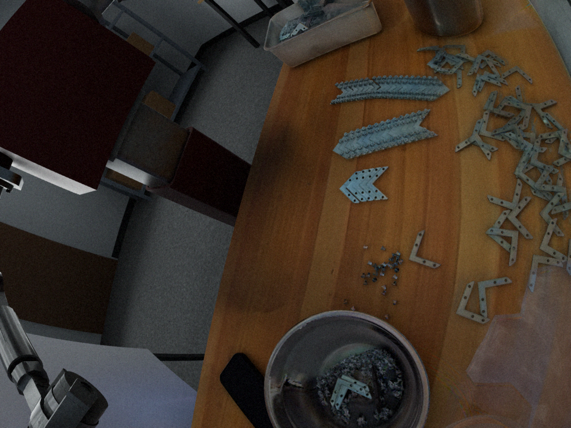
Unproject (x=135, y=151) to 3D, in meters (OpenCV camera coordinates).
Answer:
(-0.268, -0.111, 0.442)

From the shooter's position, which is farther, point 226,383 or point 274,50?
point 274,50

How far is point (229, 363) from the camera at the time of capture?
16.33 inches

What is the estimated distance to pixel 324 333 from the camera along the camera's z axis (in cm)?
31.8

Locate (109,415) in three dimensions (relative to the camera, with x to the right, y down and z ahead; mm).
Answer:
(-391, 448, 415)

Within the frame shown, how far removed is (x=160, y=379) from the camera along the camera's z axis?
27.71 inches

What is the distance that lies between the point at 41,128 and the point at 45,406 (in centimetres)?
36.8

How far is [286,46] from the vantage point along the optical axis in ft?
1.734

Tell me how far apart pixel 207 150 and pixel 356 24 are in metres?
0.407

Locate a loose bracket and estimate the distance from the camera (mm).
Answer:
[465, 312], 258 mm

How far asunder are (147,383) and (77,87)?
77.6 centimetres

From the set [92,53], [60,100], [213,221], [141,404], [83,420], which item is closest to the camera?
[83,420]

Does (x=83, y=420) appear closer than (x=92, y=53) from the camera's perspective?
Yes

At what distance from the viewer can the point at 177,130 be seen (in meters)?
0.510

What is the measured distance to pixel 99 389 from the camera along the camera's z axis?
1.635 feet

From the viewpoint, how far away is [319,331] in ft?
1.029

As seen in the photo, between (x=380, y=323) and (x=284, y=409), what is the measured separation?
0.572ft

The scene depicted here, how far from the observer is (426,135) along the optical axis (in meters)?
0.351
